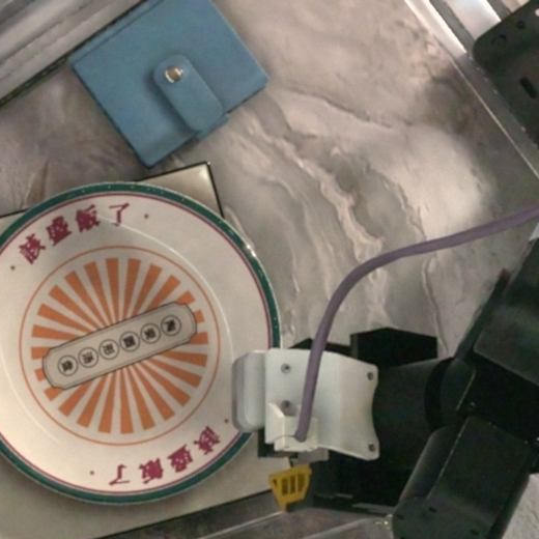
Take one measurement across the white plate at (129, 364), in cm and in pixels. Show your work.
Actual size ≈ 20.1 cm
Edge pixels: (66, 495), (166, 189)
Size in the image = √((166 - 66)² + (495 - 189)²) = 322 px
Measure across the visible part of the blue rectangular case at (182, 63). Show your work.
Actual size ≈ 9.8 cm
Edge pixels: (107, 120), (231, 27)
Size in the image = √((231 - 107)² + (120 - 27)²) = 155 px
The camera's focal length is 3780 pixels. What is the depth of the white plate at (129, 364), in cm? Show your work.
Depth = focal length × actual size / size in the image = 3780 × 20.1 / 322 = 236.0 cm
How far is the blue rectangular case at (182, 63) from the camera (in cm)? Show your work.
Depth = focal length × actual size / size in the image = 3780 × 9.8 / 155 = 239.0 cm
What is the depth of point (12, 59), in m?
2.466
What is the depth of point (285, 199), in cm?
239.6
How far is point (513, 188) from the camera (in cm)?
239.8
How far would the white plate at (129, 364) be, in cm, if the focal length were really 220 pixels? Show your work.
Depth = focal length × actual size / size in the image = 220 × 20.1 / 322 = 13.7 cm
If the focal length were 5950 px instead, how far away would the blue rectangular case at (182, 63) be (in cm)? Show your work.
Depth = focal length × actual size / size in the image = 5950 × 9.8 / 155 = 376.2 cm
